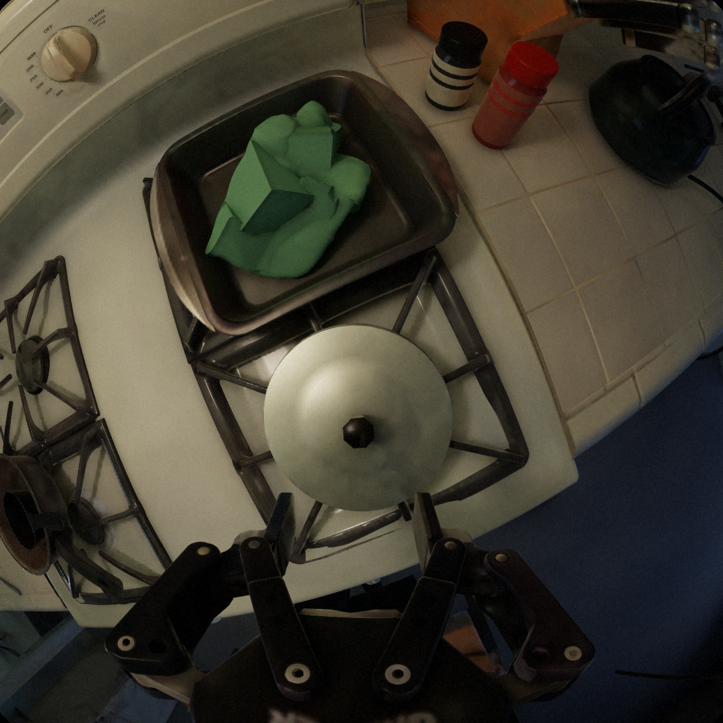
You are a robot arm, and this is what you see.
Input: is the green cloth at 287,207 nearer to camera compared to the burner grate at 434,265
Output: yes
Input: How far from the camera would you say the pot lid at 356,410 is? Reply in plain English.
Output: 0.265 metres.
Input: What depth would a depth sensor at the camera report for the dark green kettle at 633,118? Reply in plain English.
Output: 0.237 metres from the camera.
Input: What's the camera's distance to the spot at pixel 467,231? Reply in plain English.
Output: 0.308 metres or so.
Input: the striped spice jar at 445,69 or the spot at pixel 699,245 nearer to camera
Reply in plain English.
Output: the striped spice jar at 445,69
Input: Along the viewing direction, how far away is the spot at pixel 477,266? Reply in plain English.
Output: Approximately 0.309 metres.
